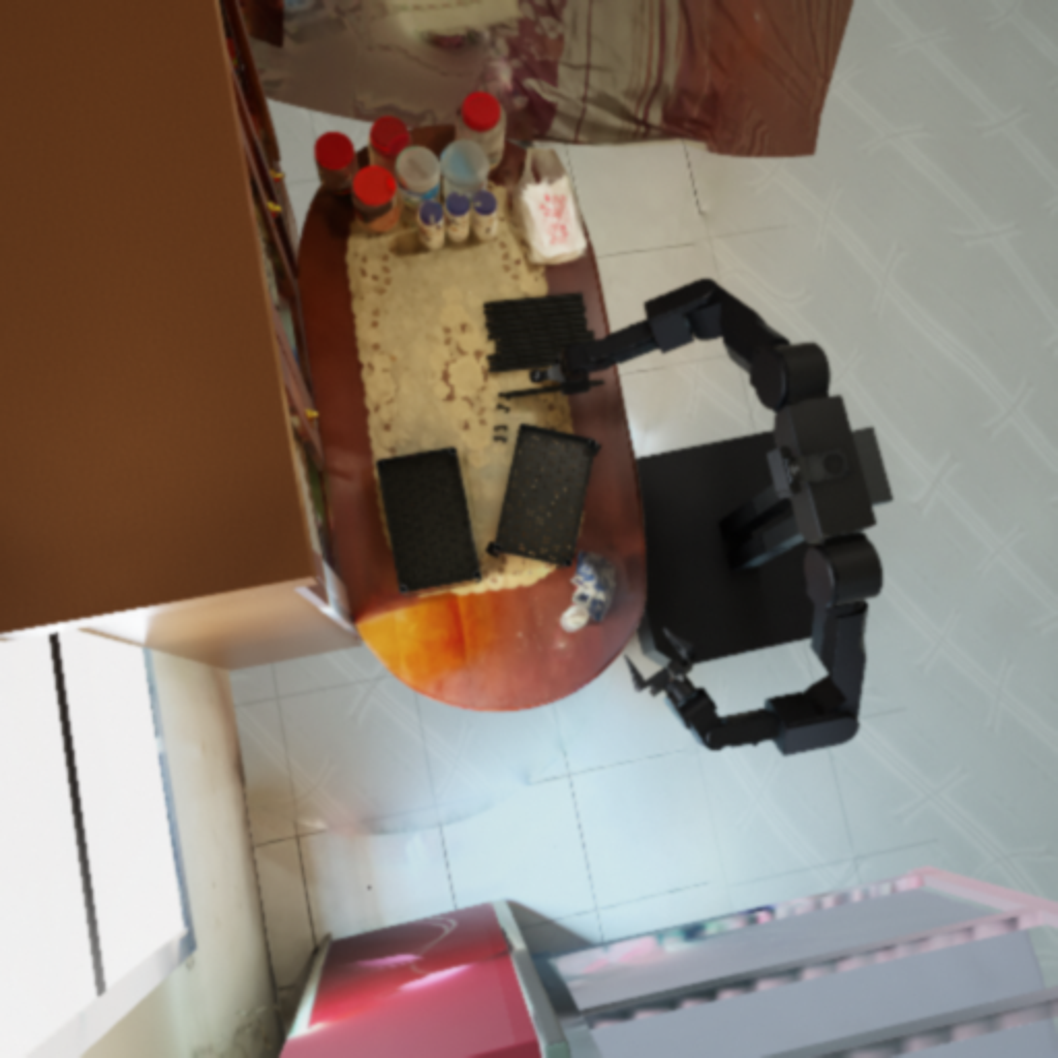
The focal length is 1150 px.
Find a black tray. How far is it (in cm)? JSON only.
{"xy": [443, 453], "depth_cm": 270.3}
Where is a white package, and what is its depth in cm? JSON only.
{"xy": [554, 224], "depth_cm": 284.1}
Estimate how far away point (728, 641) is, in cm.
322.8
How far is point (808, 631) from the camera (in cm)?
325.1
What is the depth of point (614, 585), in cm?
275.2
